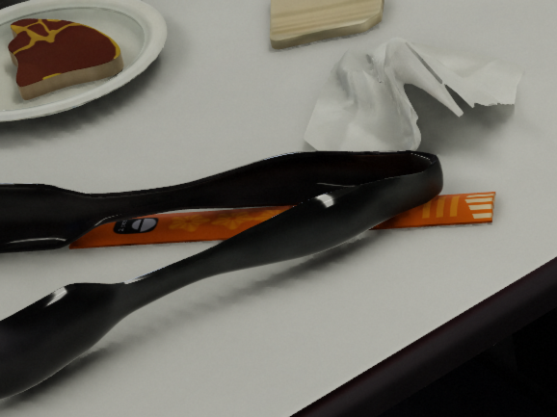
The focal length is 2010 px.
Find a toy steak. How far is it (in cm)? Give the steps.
Position in the image: (77, 51)
Opposite edges: (12, 63), (108, 35)
Size in pixels = √((108 − 12)² + (63 − 35)²) = 100 px
Actual size ≈ 6.2 cm
Distance = focal length × actual size ÷ size in pixels = 2010 × 6.2 ÷ 100 = 124.6 cm
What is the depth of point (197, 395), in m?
0.93
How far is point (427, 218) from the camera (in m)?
1.01
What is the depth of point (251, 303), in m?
0.98
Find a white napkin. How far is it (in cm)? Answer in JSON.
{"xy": [379, 102], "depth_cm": 110.5}
